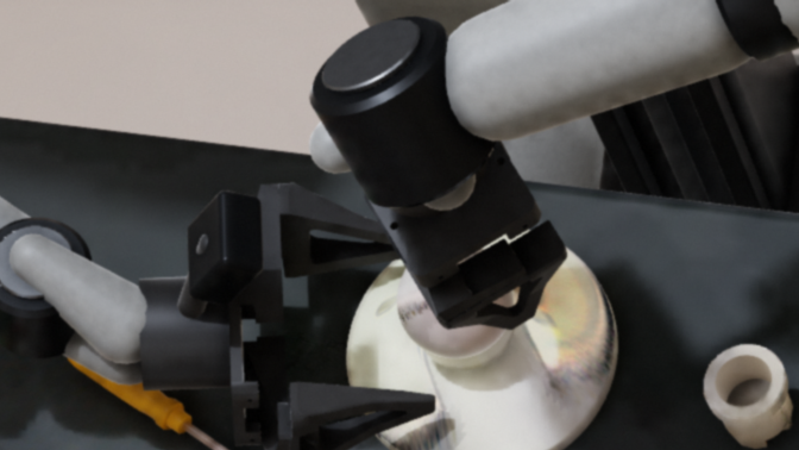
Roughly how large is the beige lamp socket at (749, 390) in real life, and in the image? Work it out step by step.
Actual size ~ 5.0 cm
Edges: (719, 353), (782, 429)
Size in pixels = sqrt((782 - 719)**2 + (429 - 353)**2) = 99 px
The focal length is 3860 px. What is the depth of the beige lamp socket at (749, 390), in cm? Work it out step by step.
Depth = focal length * actual size / size in pixels = 3860 * 5.0 / 99 = 194.9 cm
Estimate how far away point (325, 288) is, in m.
2.035
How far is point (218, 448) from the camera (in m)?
2.001
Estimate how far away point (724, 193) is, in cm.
245.6
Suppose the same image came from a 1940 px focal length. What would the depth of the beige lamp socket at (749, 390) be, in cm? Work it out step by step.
Depth = focal length * actual size / size in pixels = 1940 * 5.0 / 99 = 98.0 cm
